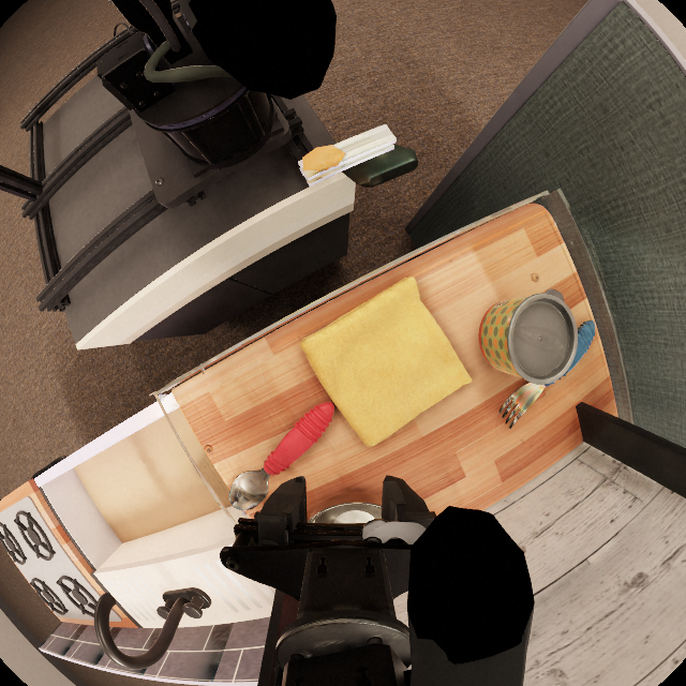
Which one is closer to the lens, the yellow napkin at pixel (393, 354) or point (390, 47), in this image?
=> The yellow napkin at pixel (393, 354).
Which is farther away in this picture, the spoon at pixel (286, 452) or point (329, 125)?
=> Point (329, 125).
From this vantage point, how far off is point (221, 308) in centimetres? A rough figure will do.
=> 56 centimetres.
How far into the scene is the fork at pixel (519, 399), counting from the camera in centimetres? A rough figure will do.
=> 26 centimetres.
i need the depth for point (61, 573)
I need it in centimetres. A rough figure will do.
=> 28 centimetres.
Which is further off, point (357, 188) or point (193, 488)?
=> Point (357, 188).
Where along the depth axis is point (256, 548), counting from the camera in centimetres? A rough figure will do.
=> 10 centimetres.
